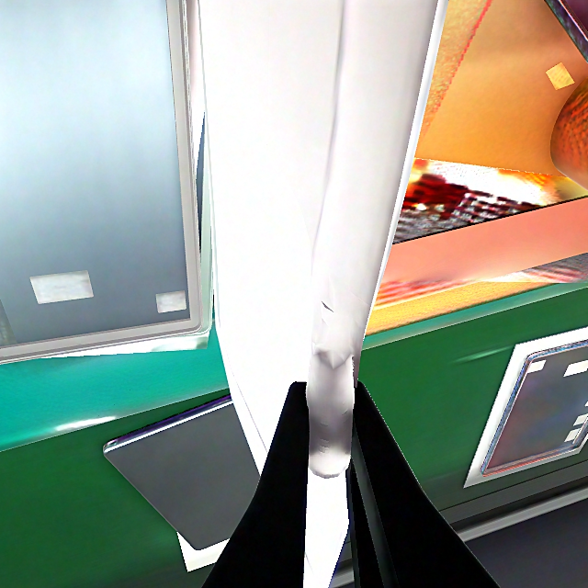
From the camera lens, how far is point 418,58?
2.61 inches

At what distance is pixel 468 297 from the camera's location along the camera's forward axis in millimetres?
442

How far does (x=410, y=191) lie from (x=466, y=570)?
12.31 inches

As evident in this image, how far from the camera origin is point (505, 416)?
25.67 inches

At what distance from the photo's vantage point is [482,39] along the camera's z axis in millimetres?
299

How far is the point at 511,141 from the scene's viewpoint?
0.351 m

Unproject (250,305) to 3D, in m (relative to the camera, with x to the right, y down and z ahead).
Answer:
(-0.019, 0.005, 0.226)

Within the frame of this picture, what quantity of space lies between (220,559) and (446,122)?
12.54 inches

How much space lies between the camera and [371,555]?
9.4cm

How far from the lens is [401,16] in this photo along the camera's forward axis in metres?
0.068

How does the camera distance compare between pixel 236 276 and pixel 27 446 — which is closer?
pixel 236 276

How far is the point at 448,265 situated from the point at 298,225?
12.09 inches

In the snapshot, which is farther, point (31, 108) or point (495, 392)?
point (495, 392)

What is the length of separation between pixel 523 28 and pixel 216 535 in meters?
0.608

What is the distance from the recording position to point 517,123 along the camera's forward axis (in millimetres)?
343

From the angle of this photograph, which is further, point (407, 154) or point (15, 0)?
point (15, 0)

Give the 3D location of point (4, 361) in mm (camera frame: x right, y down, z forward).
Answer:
(-196, 46, 343)
